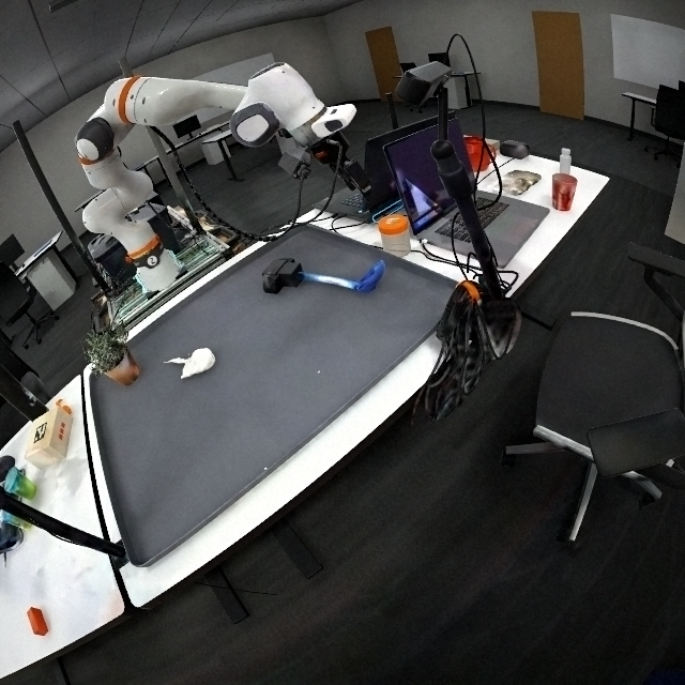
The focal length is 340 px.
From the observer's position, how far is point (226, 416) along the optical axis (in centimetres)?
58.4

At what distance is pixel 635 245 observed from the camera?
69.8 centimetres

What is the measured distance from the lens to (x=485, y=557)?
89.3 centimetres

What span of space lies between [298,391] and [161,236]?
98.8 centimetres

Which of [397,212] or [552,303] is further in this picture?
[552,303]

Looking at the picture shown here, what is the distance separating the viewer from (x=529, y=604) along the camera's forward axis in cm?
73.3

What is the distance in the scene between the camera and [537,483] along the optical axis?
3.304ft

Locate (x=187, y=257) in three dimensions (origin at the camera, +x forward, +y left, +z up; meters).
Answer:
(1.205, 0.608, 0.334)

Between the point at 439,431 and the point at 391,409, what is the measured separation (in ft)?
2.744

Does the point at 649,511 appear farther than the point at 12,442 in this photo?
Yes

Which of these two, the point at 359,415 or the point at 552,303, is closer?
the point at 359,415

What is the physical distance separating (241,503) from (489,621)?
0.926 meters

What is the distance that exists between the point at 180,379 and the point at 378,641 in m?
0.999

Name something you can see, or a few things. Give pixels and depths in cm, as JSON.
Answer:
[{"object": "beige box", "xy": [43, 447], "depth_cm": 57.1}, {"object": "red tumbler", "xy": [566, 195], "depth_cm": 75.3}, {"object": "potted plant", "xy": [128, 370], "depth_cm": 69.3}]

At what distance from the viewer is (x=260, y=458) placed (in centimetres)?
51.0

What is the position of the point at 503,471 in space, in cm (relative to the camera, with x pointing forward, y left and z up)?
(107.9, -59.0, -47.2)

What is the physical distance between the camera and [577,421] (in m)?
0.691

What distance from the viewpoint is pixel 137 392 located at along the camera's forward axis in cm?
69.0
